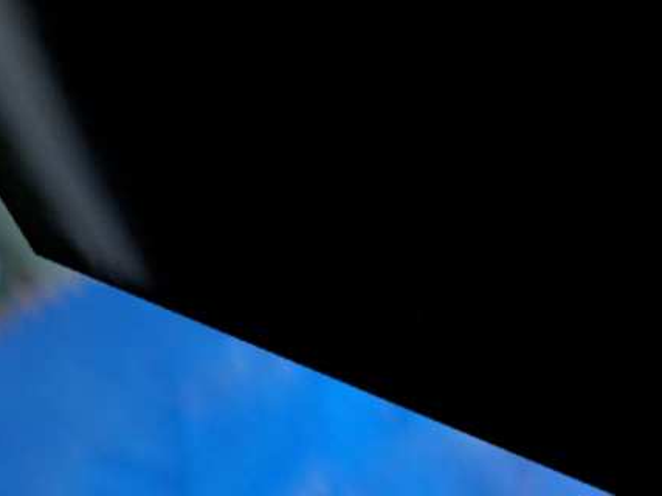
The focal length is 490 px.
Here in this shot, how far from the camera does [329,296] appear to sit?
5.201 feet

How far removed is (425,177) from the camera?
1.100m

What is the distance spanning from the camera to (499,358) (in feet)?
4.108

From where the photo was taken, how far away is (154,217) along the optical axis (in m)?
2.086

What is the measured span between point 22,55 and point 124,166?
642mm

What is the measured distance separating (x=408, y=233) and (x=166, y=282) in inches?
60.57

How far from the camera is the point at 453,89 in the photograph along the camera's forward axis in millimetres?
948

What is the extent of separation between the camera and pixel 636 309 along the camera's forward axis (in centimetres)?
94.8

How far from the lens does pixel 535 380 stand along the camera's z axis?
121.4cm

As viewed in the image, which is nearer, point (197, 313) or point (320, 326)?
point (320, 326)

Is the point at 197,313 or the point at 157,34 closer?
the point at 157,34

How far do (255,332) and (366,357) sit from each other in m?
0.615

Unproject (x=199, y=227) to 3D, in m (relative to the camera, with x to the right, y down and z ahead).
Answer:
(-0.505, -0.080, 1.883)

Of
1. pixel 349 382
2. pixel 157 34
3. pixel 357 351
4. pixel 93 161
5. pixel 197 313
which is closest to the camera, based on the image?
pixel 157 34

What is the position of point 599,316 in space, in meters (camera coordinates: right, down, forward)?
(0.563, 0.145, 1.009)

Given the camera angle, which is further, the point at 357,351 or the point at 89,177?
the point at 89,177

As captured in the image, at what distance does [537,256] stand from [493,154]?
242 mm

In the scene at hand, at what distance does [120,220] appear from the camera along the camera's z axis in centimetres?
233.3

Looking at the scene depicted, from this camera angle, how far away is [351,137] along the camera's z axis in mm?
1175

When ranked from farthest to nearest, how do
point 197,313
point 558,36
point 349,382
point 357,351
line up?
point 197,313
point 349,382
point 357,351
point 558,36

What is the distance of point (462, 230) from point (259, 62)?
65.6 centimetres

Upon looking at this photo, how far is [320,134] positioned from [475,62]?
1.481ft

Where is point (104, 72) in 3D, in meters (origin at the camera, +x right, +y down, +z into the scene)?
(-0.788, -0.613, 1.719)
